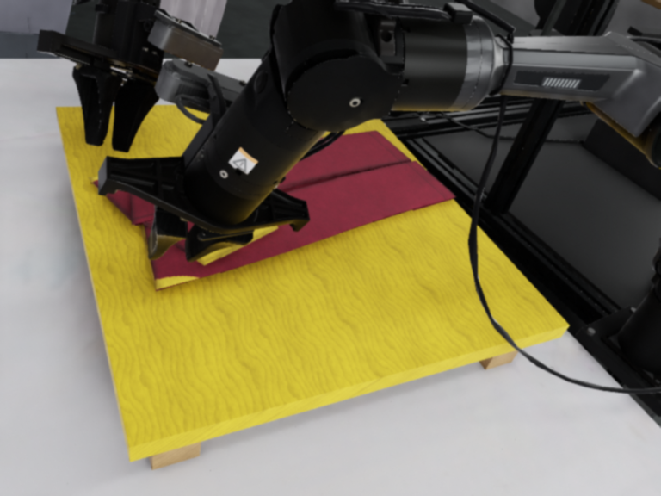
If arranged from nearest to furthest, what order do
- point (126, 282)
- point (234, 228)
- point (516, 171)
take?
point (234, 228) → point (126, 282) → point (516, 171)

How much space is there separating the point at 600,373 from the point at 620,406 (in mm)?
44

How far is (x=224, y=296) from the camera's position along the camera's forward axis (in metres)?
0.517

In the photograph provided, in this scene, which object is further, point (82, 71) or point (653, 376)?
point (653, 376)

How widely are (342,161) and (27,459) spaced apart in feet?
1.545

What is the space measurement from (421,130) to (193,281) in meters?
0.668

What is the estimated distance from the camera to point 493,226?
0.921 meters

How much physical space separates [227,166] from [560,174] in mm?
871

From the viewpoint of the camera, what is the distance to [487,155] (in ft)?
3.482

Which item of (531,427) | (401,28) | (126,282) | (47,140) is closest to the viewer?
(401,28)

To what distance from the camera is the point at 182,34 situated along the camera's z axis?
20.04 inches

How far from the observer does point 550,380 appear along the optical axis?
639mm

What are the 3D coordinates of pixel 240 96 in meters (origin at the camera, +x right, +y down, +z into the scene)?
(-0.056, -0.093, 0.346)

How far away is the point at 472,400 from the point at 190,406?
30.9 cm

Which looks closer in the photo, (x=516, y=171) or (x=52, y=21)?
(x=516, y=171)

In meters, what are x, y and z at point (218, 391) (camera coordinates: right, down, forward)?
(-0.088, 0.113, 0.441)

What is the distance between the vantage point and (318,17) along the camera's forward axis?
0.989 feet

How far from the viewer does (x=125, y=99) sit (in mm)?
585

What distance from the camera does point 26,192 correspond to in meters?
0.687

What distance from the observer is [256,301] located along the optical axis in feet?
1.707

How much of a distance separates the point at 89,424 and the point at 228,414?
5.69 inches

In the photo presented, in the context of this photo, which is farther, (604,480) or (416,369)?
(604,480)

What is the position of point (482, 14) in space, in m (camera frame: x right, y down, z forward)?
(0.090, -0.138, 0.332)
